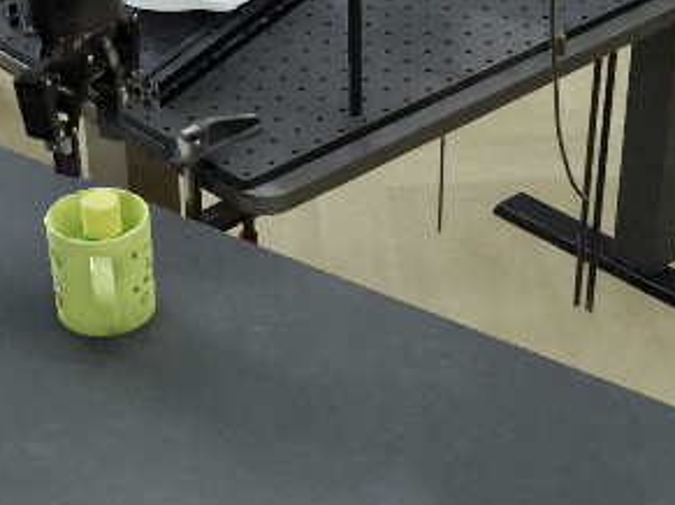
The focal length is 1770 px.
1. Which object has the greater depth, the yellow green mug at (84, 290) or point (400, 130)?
Point (400, 130)
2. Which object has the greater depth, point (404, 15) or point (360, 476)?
Point (404, 15)
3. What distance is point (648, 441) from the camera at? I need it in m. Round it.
Roughly 1.4 meters
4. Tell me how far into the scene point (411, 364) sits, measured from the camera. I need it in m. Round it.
Roughly 1.4 meters
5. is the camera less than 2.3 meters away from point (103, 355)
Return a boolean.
True
